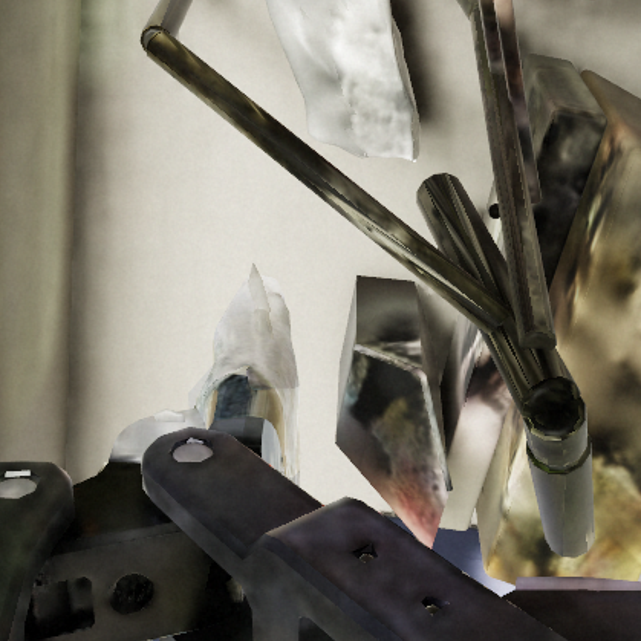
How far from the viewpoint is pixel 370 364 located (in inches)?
18.01

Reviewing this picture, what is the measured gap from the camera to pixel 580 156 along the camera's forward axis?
0.40 m

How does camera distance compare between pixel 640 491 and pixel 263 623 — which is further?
pixel 640 491

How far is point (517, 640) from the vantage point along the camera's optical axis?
0.269 feet

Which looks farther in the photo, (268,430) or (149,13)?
(149,13)

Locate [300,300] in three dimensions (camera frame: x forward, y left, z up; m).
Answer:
(0.533, 0.010, 0.010)

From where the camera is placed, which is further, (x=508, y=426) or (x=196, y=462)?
(x=508, y=426)

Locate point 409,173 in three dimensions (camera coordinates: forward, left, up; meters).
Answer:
(0.498, -0.043, 0.071)

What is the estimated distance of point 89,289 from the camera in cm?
53.5

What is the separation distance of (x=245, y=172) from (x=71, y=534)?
1.318 feet

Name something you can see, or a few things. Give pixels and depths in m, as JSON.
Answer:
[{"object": "dark packet", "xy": [381, 378], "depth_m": 0.455}, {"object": "small white packet", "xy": [331, 14], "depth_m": 0.391}, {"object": "black tripod stand", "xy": [468, 244], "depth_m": 0.331}]

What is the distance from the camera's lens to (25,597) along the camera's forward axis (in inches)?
3.86

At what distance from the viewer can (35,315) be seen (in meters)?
0.47

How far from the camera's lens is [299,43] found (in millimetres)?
394

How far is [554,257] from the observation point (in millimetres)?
430

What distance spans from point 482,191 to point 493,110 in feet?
0.46

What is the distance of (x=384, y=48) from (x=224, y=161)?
12.9cm

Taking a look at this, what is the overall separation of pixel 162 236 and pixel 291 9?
0.16m
